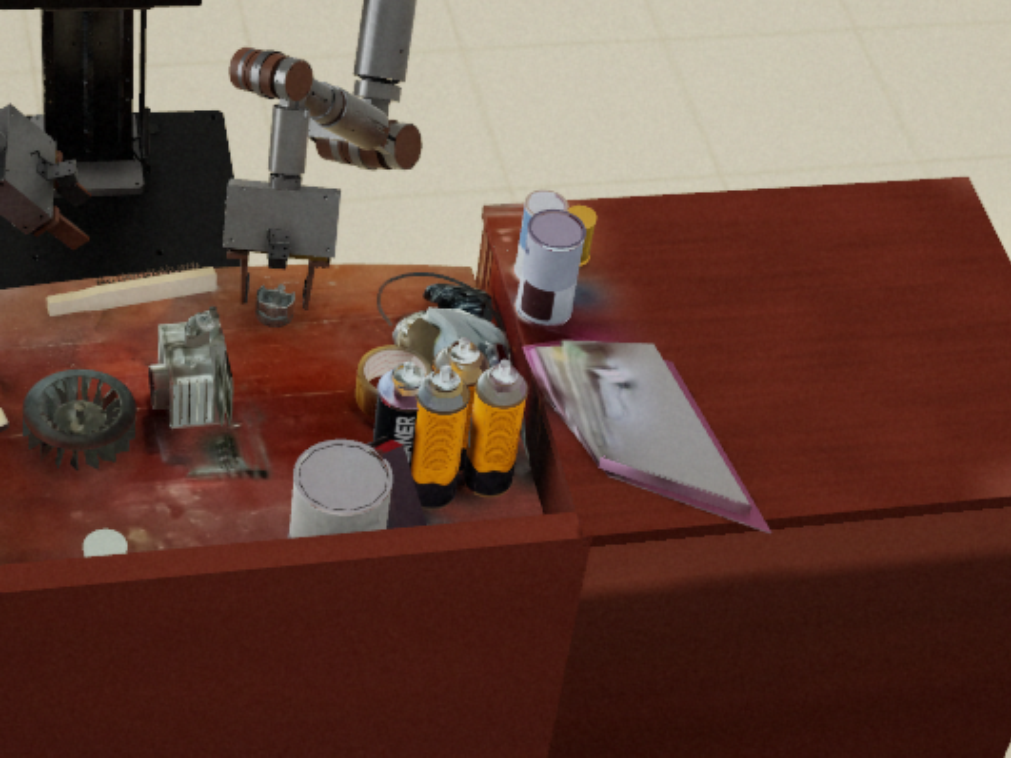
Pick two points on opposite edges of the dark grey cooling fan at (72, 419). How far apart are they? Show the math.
Actual size ≈ 13.4 cm
Endpoints: (22, 419), (135, 419)
Size in the image = 135 - 22 = 113 px
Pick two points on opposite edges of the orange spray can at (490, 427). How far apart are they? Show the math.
Actual size ≈ 6.0 cm
Endpoints: (470, 425), (519, 431)
Size in the image = √((519 - 470)² + (431 - 425)²) = 49 px
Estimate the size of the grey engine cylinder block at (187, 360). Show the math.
Actual size ≈ 13.1 cm
Endpoints: (183, 322), (196, 426)
Size in the image = √((196 - 183)² + (426 - 322)²) = 105 px
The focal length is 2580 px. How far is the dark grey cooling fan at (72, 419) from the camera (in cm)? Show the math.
Distance = focal length × actual size / size in the image = 2580 × 13.4 / 113 = 305.9 cm
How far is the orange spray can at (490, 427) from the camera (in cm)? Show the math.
Distance = focal length × actual size / size in the image = 2580 × 6.0 / 49 = 315.9 cm
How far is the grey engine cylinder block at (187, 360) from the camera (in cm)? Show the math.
Distance = focal length × actual size / size in the image = 2580 × 13.1 / 105 = 321.9 cm
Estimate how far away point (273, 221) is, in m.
3.303
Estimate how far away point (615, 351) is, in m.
3.167
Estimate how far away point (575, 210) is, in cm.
327.3
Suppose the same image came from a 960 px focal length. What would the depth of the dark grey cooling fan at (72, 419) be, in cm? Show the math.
Distance = focal length × actual size / size in the image = 960 × 13.4 / 113 = 113.8 cm
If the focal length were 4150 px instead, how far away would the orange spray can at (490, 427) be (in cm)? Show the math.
Distance = focal length × actual size / size in the image = 4150 × 6.0 / 49 = 508.2 cm
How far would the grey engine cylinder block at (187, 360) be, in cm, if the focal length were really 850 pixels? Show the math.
Distance = focal length × actual size / size in the image = 850 × 13.1 / 105 = 106.0 cm
